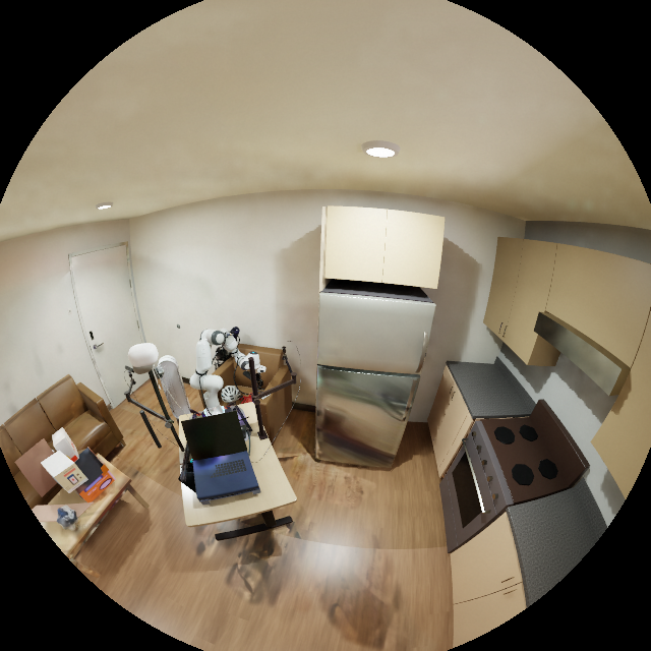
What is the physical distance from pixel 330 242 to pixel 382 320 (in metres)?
0.60

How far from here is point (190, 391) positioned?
3.00m

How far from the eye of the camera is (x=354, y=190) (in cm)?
188.7

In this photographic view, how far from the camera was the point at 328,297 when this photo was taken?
4.897ft

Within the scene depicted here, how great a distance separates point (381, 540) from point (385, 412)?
1.12 metres

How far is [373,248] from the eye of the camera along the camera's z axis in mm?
1444

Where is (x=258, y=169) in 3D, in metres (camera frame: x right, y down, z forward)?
(-0.413, -0.967, 1.226)

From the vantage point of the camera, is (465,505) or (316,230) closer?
(465,505)

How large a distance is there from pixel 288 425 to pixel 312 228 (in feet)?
7.05

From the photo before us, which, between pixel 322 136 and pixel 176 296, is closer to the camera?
pixel 322 136

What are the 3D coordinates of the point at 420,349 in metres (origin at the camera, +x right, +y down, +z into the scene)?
(0.635, 0.160, 1.507)

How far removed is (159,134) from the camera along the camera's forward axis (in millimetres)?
516

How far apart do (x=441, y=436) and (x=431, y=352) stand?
884 millimetres

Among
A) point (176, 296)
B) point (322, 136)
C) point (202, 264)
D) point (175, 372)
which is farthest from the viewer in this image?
point (176, 296)

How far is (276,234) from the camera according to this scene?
2.15 meters

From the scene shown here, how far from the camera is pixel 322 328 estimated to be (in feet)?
5.17

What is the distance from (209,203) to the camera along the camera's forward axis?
2.13 metres
